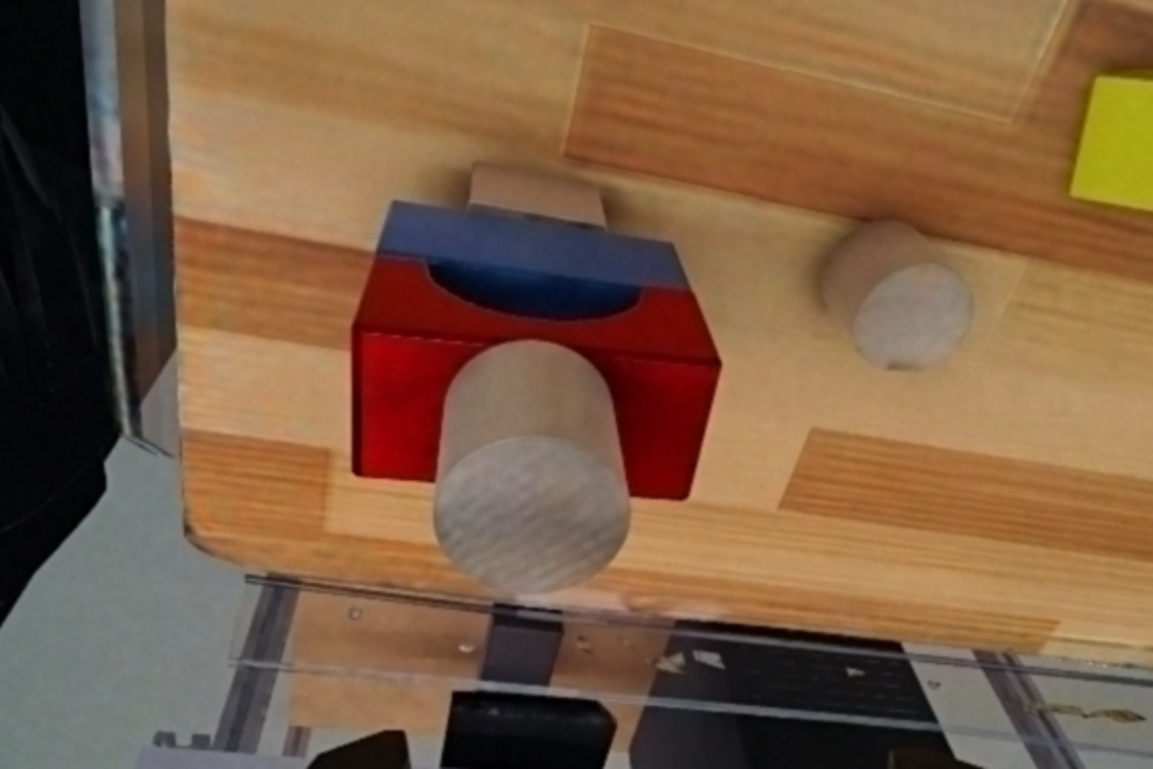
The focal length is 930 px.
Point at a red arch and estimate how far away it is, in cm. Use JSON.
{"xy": [657, 434], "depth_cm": 16.1}
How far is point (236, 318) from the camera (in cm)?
23.4
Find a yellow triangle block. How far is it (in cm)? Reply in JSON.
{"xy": [1145, 160], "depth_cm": 21.7}
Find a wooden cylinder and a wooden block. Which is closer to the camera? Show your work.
Wooden cylinder: at (518, 399), depth ≈ 13.2 cm
Wooden block: at (575, 207), depth ≈ 20.3 cm
Depths: 13.2 < 20.3
Closer: wooden cylinder
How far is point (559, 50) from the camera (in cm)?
20.4
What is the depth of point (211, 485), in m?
0.262
